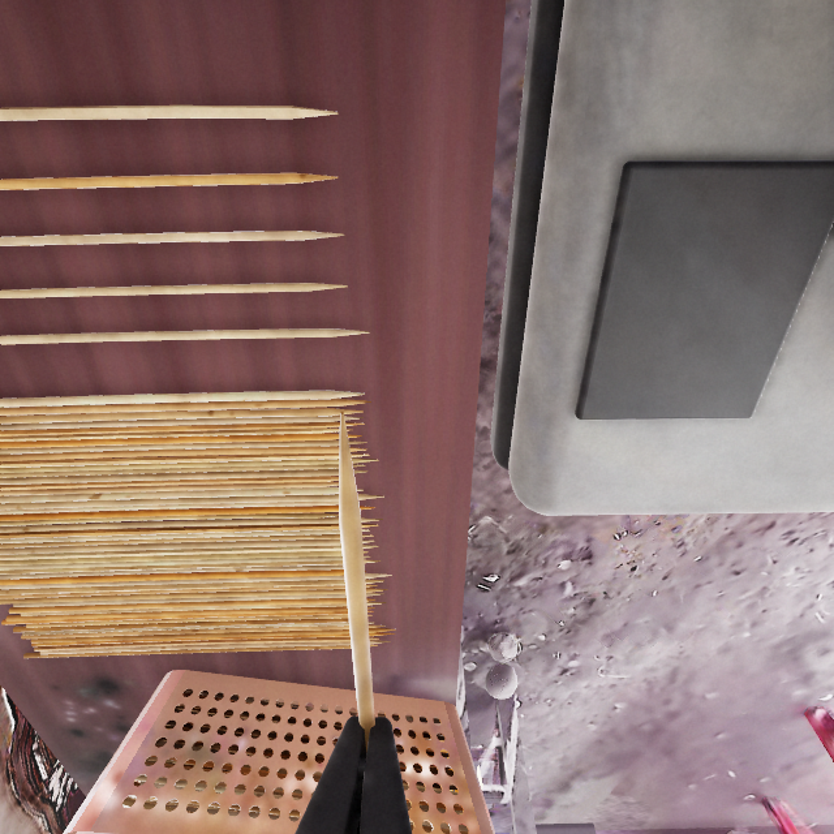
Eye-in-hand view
Question: How far past the fingertips, in the pointing direction, is the pinkish perforated basket at (127, 762) (mm)?
Answer: 134 millimeters.

Question: What's the fingertip-to-target distance if the target is the bamboo stick at (160, 524) (mm)?
Answer: 235 millimeters.

Question: Work out how far left or right the pinkish perforated basket at (127, 762) is from the claw. In mm, please.
Answer: Left: 161 millimeters.

Question: For the gripper to line up with the pinkish perforated basket at (127, 762), what vertical move in the gripper's frame is needed (mm)?
Answer: Down: 224 millimeters.

